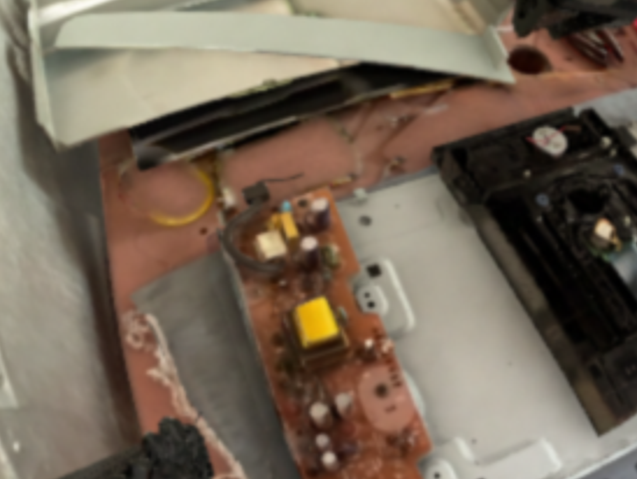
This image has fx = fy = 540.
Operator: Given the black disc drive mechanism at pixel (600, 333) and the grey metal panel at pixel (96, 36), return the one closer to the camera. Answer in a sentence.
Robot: The black disc drive mechanism at pixel (600, 333) and the grey metal panel at pixel (96, 36) differ in depth, and the closer of them is the black disc drive mechanism.
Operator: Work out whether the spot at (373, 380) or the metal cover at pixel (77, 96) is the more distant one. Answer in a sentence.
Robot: Depth comparison of the spot at (373, 380) and the metal cover at pixel (77, 96): the farther is the metal cover at pixel (77, 96).
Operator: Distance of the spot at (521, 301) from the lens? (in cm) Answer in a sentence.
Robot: Seen from the camera, the spot at (521, 301) lies at a depth of 30.9 centimetres.
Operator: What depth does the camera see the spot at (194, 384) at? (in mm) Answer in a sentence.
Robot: Measured from the camera, the spot at (194, 384) is 307 millimetres away.
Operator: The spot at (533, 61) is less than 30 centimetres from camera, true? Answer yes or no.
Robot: No
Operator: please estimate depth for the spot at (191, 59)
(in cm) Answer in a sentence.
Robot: The spot at (191, 59) lies at roughly 38.5 centimetres from the camera.
